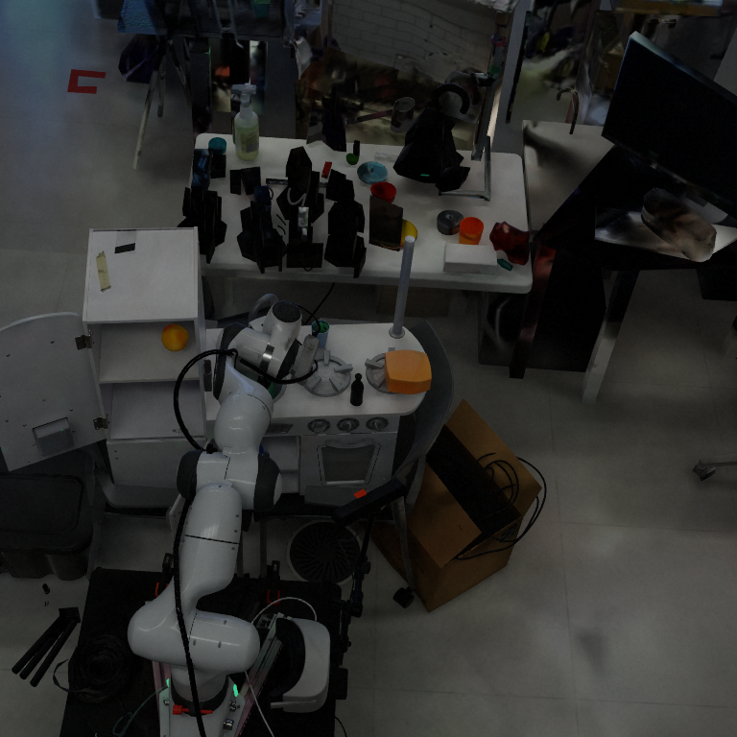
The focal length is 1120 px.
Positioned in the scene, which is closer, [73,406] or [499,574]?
[73,406]

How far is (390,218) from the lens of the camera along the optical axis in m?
3.557

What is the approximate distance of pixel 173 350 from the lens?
8.880ft

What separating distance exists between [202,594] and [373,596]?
55.23 inches

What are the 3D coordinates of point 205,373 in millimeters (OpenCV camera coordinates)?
(-405, 13, 2791)

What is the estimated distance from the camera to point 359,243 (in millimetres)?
3501

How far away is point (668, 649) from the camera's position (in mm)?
3466

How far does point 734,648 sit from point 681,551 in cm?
35.1

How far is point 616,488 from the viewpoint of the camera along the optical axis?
381.1 centimetres

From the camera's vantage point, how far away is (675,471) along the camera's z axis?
387.0 centimetres

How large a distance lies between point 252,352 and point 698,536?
1884mm

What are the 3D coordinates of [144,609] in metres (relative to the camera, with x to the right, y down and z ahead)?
(-0.433, 0.467, 2.165)

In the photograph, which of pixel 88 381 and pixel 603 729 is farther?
pixel 603 729

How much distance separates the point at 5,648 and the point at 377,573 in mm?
1146

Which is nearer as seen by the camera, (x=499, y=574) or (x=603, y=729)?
(x=603, y=729)

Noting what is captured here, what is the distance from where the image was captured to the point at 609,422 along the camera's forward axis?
3.979 meters

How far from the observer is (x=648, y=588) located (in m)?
3.589
